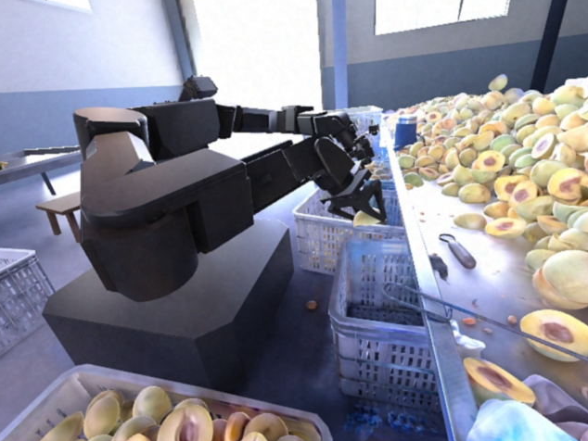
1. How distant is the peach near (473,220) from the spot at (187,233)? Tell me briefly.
About 61.4 cm.
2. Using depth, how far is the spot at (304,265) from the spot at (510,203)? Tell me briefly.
About 76.1 cm.
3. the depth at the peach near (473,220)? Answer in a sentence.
Its depth is about 62.5 cm.
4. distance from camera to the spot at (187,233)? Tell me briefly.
30.4 cm.
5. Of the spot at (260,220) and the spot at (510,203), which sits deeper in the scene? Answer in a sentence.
I'd go with the spot at (260,220).
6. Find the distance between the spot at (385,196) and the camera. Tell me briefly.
About 124.9 cm.
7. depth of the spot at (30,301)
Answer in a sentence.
It's about 103.5 cm away.
